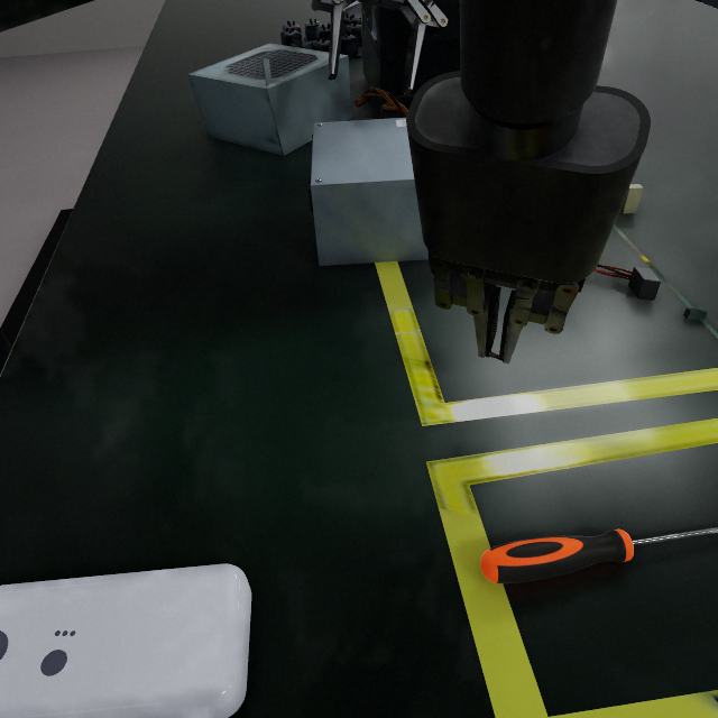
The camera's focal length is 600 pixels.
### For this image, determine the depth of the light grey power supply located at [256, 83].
758 mm

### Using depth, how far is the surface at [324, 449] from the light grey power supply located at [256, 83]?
544 mm

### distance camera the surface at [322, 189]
540 mm

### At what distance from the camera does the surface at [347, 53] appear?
1098 mm

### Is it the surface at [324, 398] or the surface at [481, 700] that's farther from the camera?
the surface at [324, 398]

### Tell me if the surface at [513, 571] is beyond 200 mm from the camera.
yes

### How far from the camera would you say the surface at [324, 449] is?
421 mm

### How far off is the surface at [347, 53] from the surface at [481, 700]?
1089 mm

